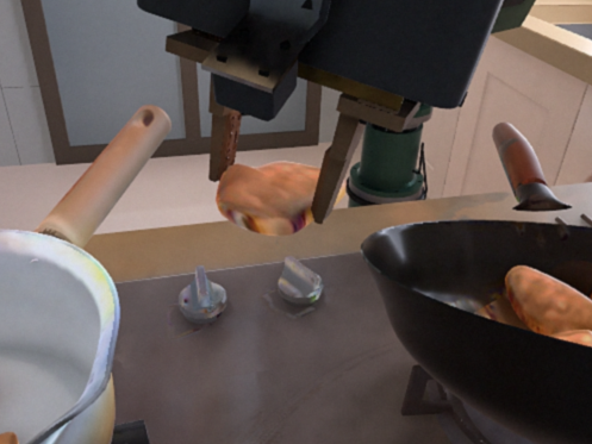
Q: Of the stove knob @ x=212, y=300 and the pan grate @ x=428, y=407, which one is farther from the camera?
A: stove knob
Q: I need to know which of point x=254, y=338 and point x=419, y=348 is farther from the camera.
A: point x=254, y=338
Q: Is the separation between point x=372, y=344 and the camera under 300 mm? (Y/N)
A: N
Q: So how far away from us is point x=232, y=101 in this picture, in mm?
A: 199
Q: Estimate how far from the lens point x=427, y=267 is. Use mm.
A: 431
Q: how far away is point x=250, y=267 from the camera in this shot
Use mm.
A: 562
